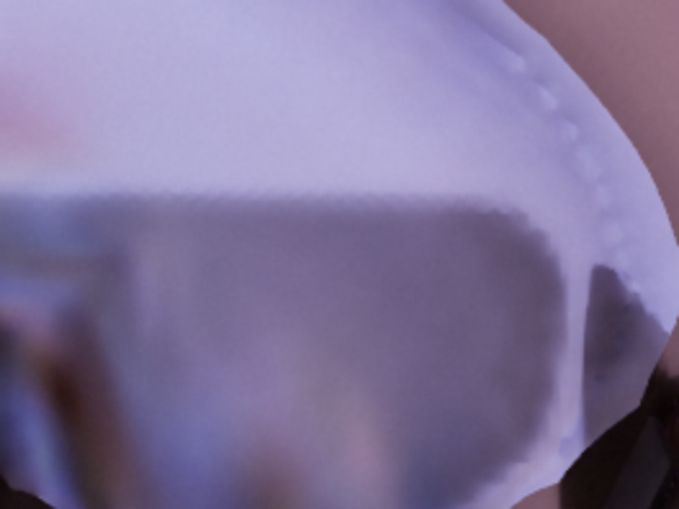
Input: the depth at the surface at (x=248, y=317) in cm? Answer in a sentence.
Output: The estimated depth of the surface at (x=248, y=317) from the camera is 19.5 centimeters.
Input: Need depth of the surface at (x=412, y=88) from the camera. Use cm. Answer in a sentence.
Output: The depth at the surface at (x=412, y=88) is 19.0 centimeters.
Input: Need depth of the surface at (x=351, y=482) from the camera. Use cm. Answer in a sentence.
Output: The z-distance from the camera to the surface at (x=351, y=482) is 20.4 centimeters.
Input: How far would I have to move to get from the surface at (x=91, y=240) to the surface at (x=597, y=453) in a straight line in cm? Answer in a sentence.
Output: The distance of the surface at (x=91, y=240) from the surface at (x=597, y=453) is about 6.8 centimeters.
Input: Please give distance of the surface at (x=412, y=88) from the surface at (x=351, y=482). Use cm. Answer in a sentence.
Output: A straight line from the surface at (x=412, y=88) to the surface at (x=351, y=482) would be 4.2 centimeters long.
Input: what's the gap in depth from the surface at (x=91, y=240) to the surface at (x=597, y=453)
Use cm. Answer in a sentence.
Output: Measured from the camera, the surface at (x=597, y=453) sits behind the surface at (x=91, y=240) by 3.4 centimeters.
